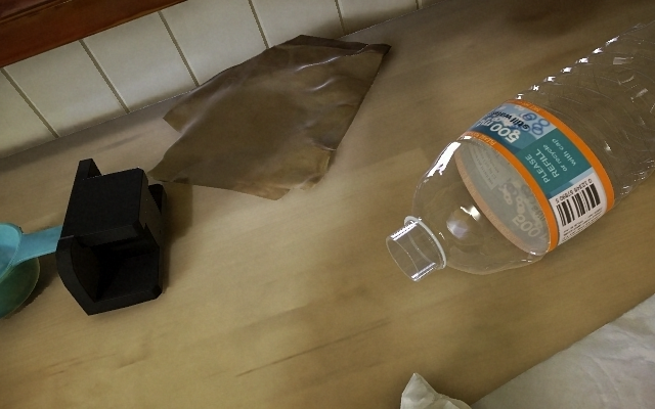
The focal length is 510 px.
Of the brown paper located at (295,130) and the surface at (218,45), which has the smaller depth? -> brown paper located at (295,130)
In terms of depth, which comes first from the camera: the surface at (339,64) or the surface at (565,193)? -> surface at (565,193)
distance from camera to the surface at (2,211)? Report lengths in centimeters. Leave out the unit. -> 42.3
